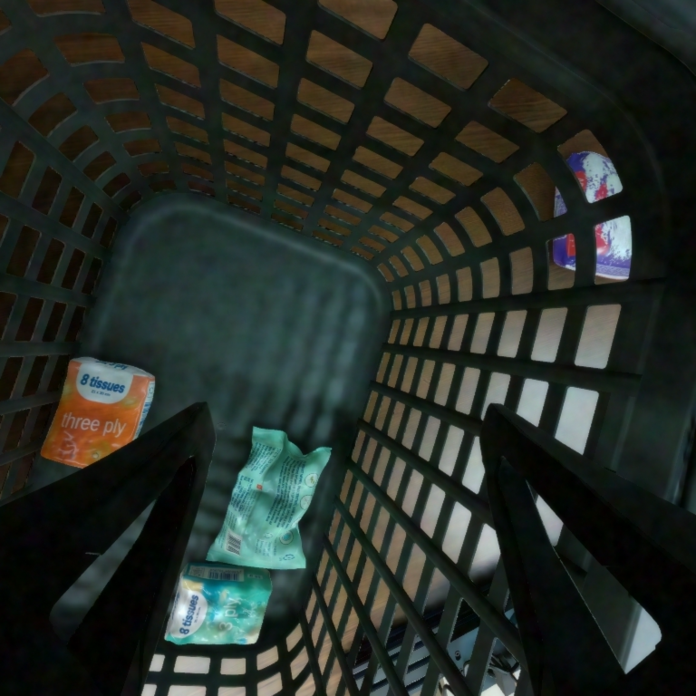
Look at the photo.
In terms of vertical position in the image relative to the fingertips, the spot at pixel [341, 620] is further down.
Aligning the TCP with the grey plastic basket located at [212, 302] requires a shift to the left.
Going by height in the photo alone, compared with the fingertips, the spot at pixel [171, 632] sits lower.
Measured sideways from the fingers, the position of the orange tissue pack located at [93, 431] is 0.185 m to the left.
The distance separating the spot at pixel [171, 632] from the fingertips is 0.299 m.
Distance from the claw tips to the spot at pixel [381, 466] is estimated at 0.294 m.
